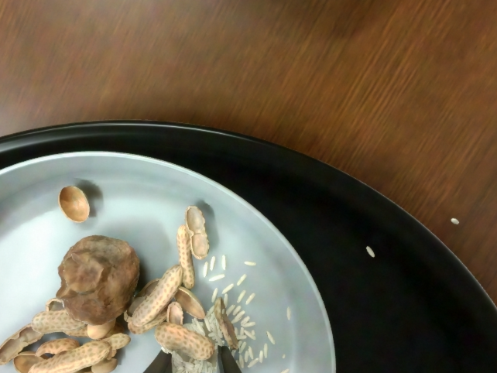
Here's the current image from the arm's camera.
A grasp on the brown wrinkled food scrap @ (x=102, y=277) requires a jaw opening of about 3.2 cm.
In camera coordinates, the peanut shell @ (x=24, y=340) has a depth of 12.5 cm.
